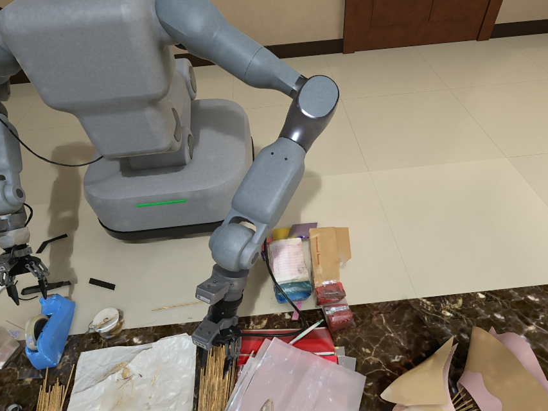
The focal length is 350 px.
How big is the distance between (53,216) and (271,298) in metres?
0.99

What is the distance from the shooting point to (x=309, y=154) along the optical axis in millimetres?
1587

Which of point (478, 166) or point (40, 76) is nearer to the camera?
point (40, 76)

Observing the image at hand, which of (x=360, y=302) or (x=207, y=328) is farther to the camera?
(x=360, y=302)

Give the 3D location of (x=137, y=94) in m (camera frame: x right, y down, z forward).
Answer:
(-0.311, -0.255, 0.804)

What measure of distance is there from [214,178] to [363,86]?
1252 millimetres

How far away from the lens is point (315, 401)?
86.4 centimetres

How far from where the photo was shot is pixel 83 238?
1348 millimetres

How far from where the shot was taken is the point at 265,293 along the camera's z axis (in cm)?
111.8

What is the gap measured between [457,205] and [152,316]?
115.4 cm

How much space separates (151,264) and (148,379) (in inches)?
15.49

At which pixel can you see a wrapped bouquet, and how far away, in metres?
[511, 361], 0.752 metres

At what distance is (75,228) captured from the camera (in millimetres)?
1389

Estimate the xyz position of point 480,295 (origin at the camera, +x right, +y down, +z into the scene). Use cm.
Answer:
(63.6, 27.8, 104.7)

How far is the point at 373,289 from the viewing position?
109.3cm

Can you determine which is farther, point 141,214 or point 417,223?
point 417,223

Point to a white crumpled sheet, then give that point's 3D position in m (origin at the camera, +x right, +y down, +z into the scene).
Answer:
(180,374), at (-0.257, 0.466, 0.964)

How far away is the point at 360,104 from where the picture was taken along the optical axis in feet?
6.05

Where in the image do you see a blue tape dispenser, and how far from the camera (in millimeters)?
[62,320], 1071 millimeters

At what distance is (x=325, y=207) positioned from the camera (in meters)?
1.35
